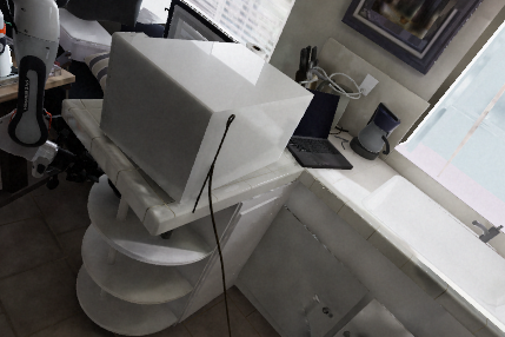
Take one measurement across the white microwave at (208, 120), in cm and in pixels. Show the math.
Physical size ~ 58.6 cm
Edge pixels: (110, 47), (266, 164)
Size in the image = sqrt((266 - 110)**2 + (164 - 47)**2) = 195 px
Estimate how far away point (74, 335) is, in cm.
143.8
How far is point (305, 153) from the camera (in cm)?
144.6
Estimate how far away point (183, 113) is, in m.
0.781
